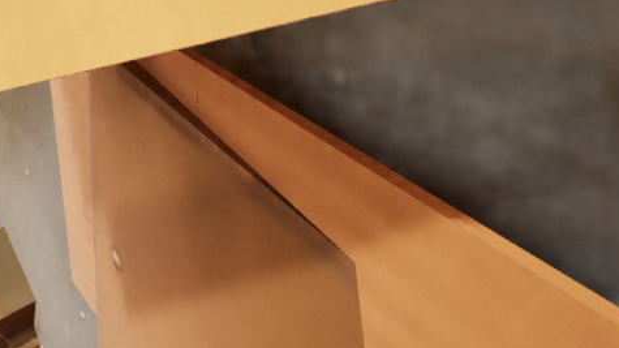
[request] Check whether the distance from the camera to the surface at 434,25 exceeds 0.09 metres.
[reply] yes
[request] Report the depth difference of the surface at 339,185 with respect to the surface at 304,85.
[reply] about -0.041 metres
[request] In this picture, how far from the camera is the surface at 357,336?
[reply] about 0.150 metres
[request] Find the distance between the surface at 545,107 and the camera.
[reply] about 0.132 metres
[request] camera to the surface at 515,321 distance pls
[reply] about 0.114 metres
